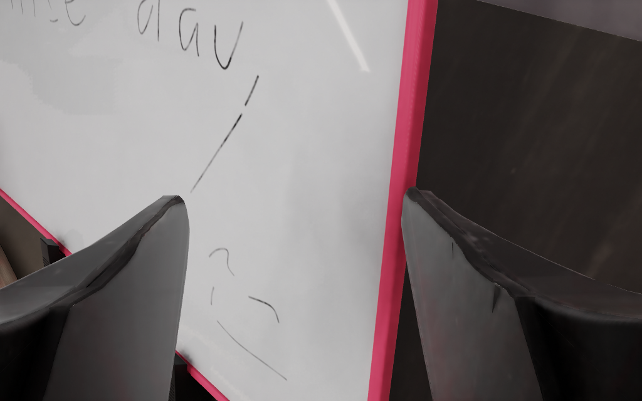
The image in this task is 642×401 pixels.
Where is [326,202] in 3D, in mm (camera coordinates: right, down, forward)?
(2, 0, 190)

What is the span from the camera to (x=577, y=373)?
2.75 inches

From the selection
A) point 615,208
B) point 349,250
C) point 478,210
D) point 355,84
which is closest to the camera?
point 355,84

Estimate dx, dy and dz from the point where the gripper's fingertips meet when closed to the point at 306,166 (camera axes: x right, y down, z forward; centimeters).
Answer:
(0.2, -0.6, 4.7)

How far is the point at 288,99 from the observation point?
0.623 ft

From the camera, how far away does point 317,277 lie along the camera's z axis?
0.204 meters

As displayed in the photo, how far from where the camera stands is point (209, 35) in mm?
212

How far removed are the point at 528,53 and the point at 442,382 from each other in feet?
0.706

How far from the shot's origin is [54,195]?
0.377 m

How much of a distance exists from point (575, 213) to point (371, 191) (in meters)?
0.122

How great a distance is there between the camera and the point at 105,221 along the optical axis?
32.8 cm

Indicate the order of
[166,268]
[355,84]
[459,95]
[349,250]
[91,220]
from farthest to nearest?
[91,220] → [459,95] → [349,250] → [355,84] → [166,268]

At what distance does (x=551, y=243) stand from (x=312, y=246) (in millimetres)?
112

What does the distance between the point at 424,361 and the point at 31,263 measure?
0.319 meters

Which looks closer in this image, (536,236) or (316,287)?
(316,287)

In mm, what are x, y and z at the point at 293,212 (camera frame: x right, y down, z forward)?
(-9, 4, 204)

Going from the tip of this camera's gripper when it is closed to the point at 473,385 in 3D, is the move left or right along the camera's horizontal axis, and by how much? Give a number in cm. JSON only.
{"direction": "right", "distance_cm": 3.2}

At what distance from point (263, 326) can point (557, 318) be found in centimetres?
17.5

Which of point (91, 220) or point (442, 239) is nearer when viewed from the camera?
point (442, 239)

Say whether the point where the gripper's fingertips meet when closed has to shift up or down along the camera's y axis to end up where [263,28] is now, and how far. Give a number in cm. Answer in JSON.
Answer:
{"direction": "up", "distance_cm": 4.9}

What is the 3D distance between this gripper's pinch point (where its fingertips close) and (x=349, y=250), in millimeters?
50

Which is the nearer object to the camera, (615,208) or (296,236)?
(296,236)

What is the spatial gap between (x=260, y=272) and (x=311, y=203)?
47 millimetres

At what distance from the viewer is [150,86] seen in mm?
253

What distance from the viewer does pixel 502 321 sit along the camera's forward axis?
0.086 metres

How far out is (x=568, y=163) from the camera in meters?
0.263

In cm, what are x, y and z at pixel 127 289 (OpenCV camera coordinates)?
(-3.3, 1.5, 10.3)
